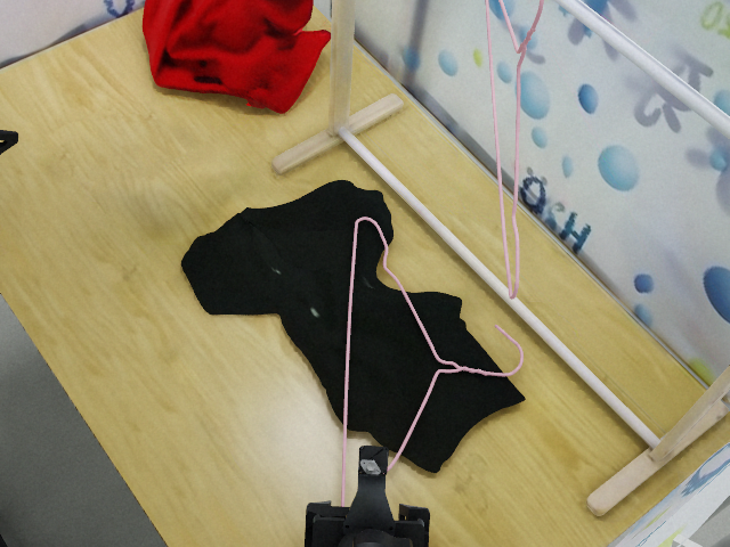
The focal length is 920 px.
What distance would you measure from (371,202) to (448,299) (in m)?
0.17

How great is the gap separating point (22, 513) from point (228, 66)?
3.151 ft

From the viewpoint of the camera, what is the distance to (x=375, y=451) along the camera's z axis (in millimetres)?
817

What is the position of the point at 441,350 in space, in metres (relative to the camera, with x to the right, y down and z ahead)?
(0.090, 0.090, 1.074)

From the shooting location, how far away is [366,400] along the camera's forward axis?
1.03 metres

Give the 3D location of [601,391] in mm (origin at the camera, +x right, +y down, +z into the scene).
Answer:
(270, 135, 1052)

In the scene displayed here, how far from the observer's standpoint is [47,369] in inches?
72.60

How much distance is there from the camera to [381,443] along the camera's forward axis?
101.0 centimetres

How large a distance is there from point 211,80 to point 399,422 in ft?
1.80

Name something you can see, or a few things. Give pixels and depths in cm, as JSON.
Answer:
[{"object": "black shirt", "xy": [302, 241], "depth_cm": 113.4}, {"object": "pink wire hanger", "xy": [513, 295], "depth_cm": 86.6}]

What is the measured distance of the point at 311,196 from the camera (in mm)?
1165

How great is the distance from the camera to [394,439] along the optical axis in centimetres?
101.3

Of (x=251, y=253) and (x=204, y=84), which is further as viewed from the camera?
(x=204, y=84)

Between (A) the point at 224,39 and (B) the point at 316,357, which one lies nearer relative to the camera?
(B) the point at 316,357

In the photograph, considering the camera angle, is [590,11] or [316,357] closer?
[590,11]

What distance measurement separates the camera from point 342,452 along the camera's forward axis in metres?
1.00

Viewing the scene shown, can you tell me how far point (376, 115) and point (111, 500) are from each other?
3.030 feet

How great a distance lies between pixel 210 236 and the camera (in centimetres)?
114.7
